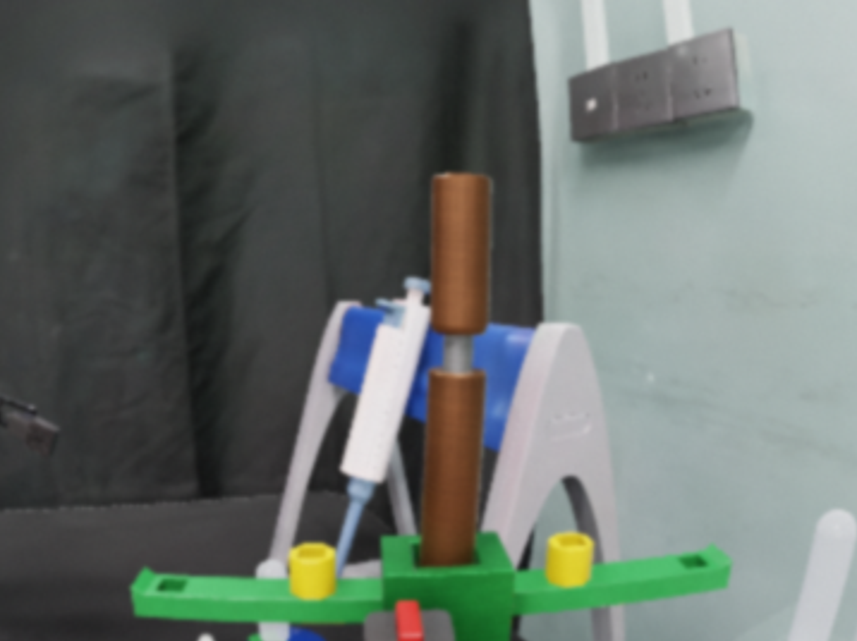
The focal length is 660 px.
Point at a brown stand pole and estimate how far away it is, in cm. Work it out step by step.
Position in the image: (470, 271)
Opposite edges: (450, 566), (463, 174)
Apparent span = √((463 - 450)² + (566 - 174)²) = 392 px
Actual span ≈ 10.5 cm
Depth = focal length · actual span / apparent span = 660 · 10.5 / 392 = 17.7 cm
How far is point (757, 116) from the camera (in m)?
0.547
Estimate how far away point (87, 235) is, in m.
0.736
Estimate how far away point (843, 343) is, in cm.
47.9
